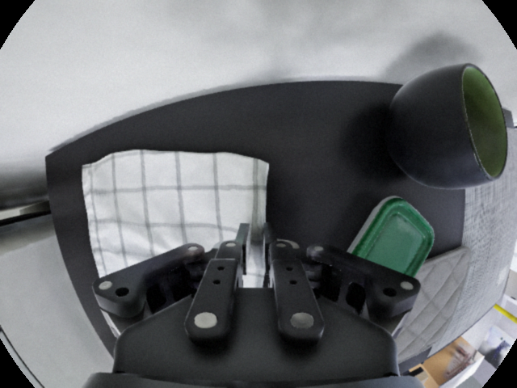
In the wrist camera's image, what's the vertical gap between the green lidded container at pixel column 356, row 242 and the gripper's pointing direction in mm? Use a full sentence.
From the hand camera's perspective, the green lidded container at pixel column 356, row 242 is offset from the gripper centerline by 13 millimeters down.
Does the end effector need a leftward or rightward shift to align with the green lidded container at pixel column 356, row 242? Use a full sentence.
Compared with the jaws, the green lidded container at pixel column 356, row 242 is off to the right.
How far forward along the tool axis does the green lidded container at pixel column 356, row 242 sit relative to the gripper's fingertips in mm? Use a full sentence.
Projected onto the approach axis, the distance from the fingertips to the green lidded container at pixel column 356, row 242 comes to 9 millimeters.
